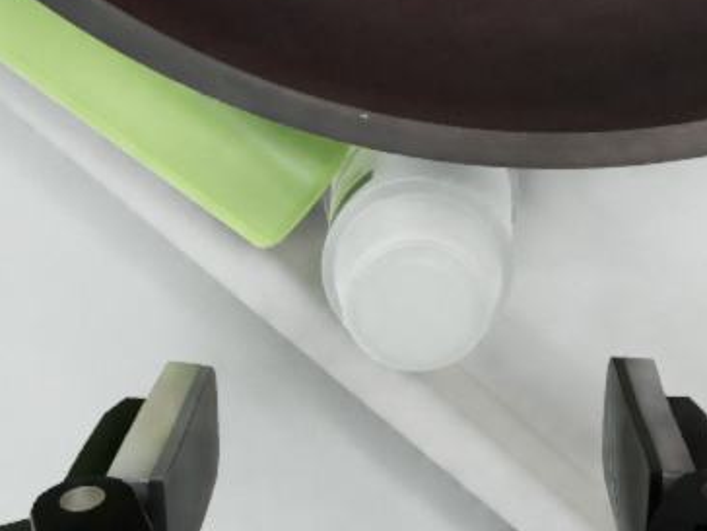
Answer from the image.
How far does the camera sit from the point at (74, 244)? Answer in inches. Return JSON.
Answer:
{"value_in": 11.8}
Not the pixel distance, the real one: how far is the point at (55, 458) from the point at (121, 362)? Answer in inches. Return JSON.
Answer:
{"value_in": 1.4}
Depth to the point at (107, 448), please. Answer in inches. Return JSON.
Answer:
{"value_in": 6.6}
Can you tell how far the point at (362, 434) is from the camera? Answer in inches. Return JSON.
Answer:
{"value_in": 12.4}
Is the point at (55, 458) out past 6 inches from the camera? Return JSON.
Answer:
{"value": true}
